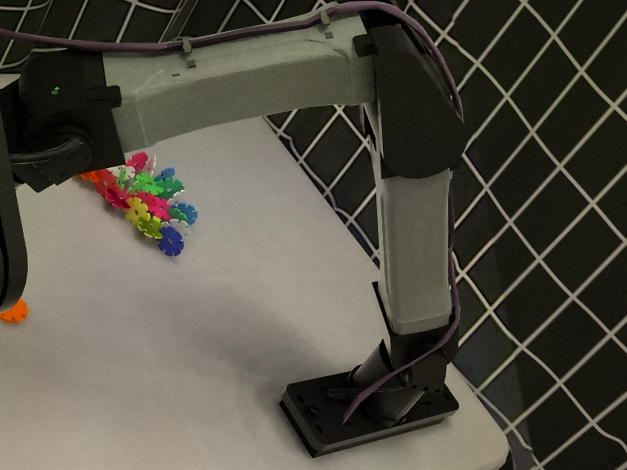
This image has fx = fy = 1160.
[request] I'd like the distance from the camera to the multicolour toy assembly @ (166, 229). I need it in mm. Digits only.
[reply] 1146
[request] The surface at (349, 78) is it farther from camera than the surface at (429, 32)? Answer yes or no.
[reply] No
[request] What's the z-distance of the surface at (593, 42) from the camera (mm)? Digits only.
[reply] 1129
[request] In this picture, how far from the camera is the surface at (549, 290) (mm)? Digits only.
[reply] 1187
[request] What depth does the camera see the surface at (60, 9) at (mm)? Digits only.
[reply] 1251
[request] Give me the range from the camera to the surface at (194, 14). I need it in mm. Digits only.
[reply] 1427
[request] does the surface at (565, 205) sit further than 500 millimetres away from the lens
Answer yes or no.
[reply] Yes
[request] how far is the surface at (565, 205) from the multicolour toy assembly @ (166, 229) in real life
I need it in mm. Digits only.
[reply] 401
